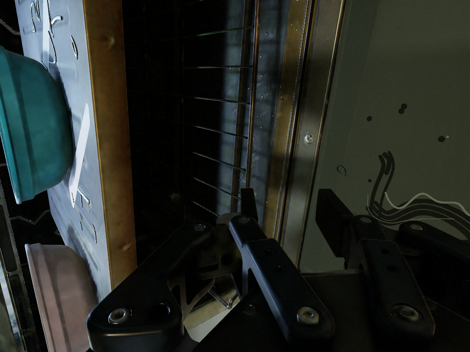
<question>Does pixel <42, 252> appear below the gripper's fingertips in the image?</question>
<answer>Yes.</answer>
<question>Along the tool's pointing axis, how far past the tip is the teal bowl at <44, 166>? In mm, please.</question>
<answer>38mm.</answer>
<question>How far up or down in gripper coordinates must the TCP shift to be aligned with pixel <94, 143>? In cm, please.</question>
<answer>Up: 3.4cm.</answer>
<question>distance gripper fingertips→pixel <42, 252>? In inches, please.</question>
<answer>8.2in.</answer>
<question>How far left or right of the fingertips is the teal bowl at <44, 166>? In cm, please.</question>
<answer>Left: 15.9cm.</answer>
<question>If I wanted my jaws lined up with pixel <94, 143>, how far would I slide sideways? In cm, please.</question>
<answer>Left: 11.2cm.</answer>
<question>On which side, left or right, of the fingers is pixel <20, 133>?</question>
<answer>Left.</answer>
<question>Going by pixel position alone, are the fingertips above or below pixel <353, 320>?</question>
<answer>Above.</answer>
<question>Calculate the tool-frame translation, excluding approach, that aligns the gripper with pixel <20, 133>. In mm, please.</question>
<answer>Left: 160mm and up: 39mm.</answer>
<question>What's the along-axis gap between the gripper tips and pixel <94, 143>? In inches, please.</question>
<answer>0.6in.</answer>
